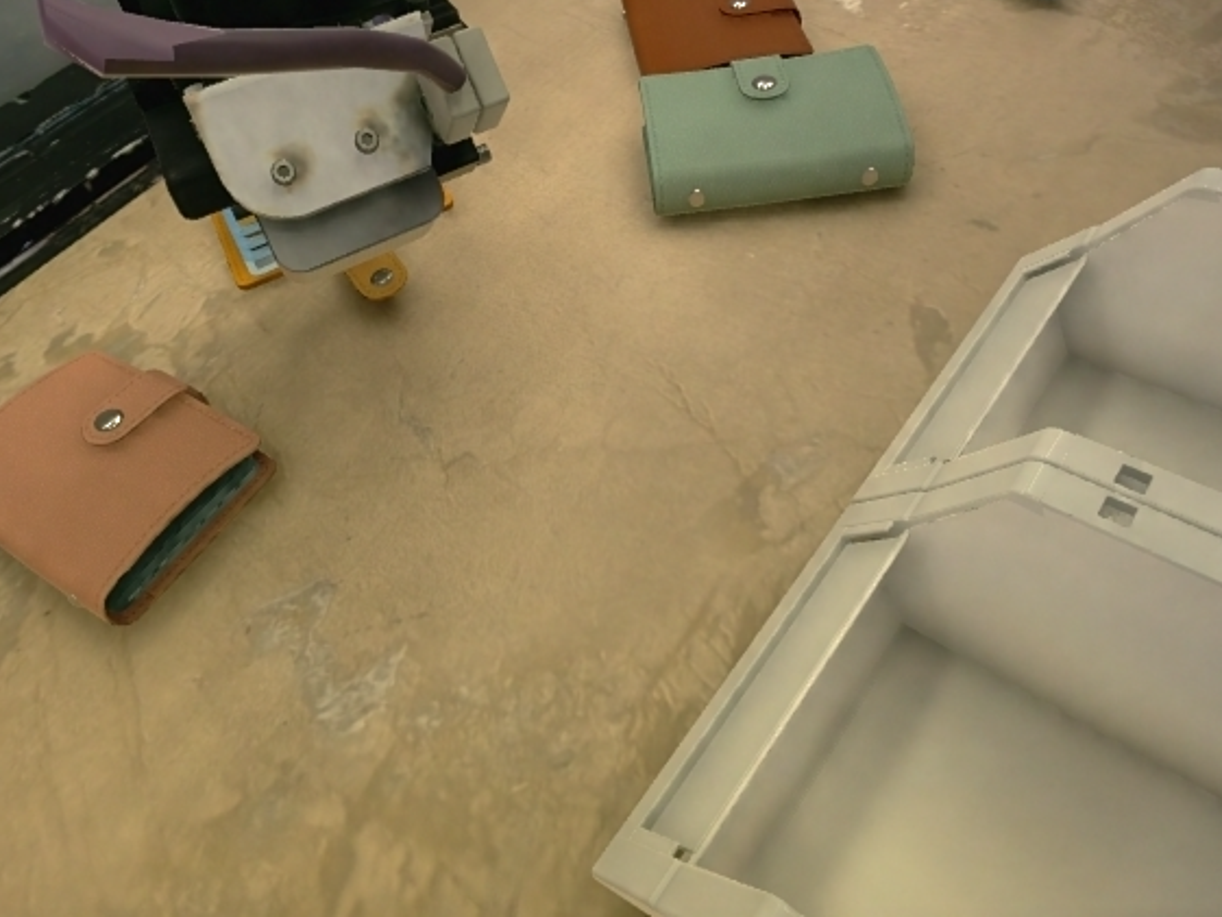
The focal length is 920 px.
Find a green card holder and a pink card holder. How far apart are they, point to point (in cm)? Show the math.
Green card holder: at (746, 151), depth ≈ 38.3 cm
Pink card holder: at (118, 486), depth ≈ 31.4 cm
Gap in the image plane ≈ 26.4 cm
Depth gap = 38.3 − 31.4 = 6.9 cm
Straight-line distance = √(gap in the image plane² + depth gap²) = √(26.4² + 6.9²) = 27.3 cm
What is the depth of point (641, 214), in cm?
40.4
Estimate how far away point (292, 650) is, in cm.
29.0
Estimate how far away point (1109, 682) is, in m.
0.219
